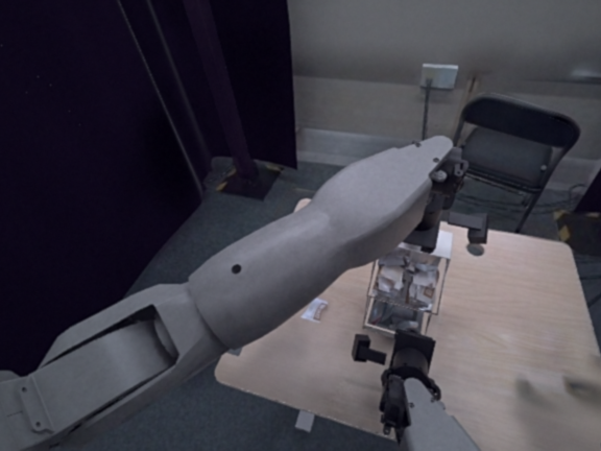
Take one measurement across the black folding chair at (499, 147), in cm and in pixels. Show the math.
True span ≈ 46.2 cm
Endpoints: (459, 122), (549, 179)
Apparent span = √((549 − 459)² + (179 − 122)²) = 107 px
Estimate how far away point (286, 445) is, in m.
1.20
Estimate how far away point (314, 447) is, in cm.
119.5
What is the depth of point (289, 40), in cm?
159.4
